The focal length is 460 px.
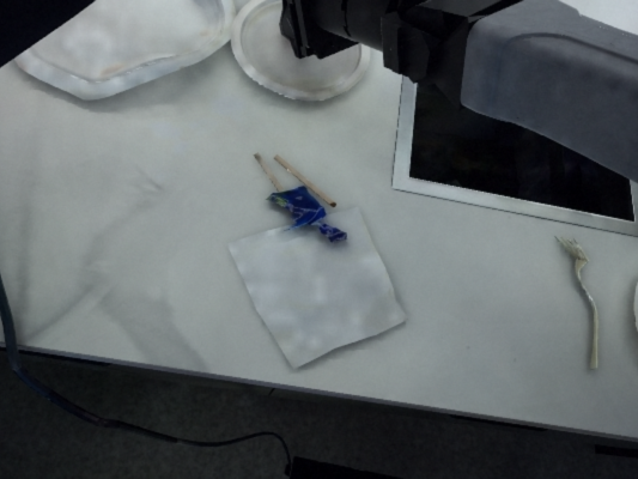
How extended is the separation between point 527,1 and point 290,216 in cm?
25.7

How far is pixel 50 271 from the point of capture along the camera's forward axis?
0.393 meters

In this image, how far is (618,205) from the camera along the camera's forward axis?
52.0 cm

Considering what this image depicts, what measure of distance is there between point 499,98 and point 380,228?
196 mm

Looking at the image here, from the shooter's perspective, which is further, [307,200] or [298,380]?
[307,200]

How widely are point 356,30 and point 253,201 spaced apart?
0.580 feet

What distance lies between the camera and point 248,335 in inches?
15.56

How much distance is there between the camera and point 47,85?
0.455m

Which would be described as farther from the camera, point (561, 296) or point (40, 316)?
point (561, 296)

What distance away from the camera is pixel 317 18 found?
40.8 centimetres

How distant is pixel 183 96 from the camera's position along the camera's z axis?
472 millimetres

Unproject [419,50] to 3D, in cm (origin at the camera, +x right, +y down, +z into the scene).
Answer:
(6.5, -12.3, 29.7)

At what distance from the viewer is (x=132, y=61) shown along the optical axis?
0.453m

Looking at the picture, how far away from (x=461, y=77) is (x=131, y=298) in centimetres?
31.2

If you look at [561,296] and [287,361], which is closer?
[287,361]

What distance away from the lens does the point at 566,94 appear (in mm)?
238

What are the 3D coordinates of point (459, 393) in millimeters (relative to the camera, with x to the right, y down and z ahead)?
(123, 136, 401)

